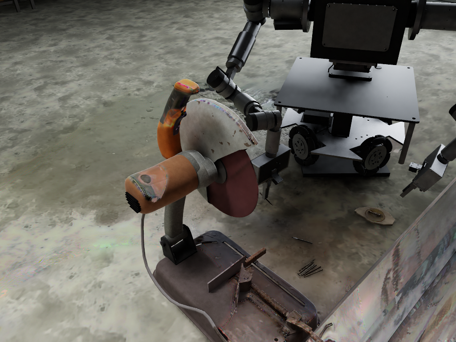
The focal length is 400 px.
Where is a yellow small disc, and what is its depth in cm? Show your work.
Pixel: (374, 217)
Edge pixels: (365, 215), (384, 215)
Size in pixels = 384 − 365 = 19 px
Physical size ≈ 7.0 cm
Depth = focal length × physical size ÷ size in pixels = 400 × 7.0 ÷ 19 = 147.4 cm
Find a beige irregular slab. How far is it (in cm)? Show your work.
Pixel: (386, 222)
Edge pixels: (354, 211), (394, 219)
Size in pixels = √((394 − 354)² + (219 − 211)²) = 41 px
Physical size ≈ 14.0 cm
Depth = focal length × physical size ÷ size in pixels = 400 × 14.0 ÷ 41 = 136.6 cm
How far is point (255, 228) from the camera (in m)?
1.407
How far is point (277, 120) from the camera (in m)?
1.180
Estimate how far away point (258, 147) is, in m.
1.830
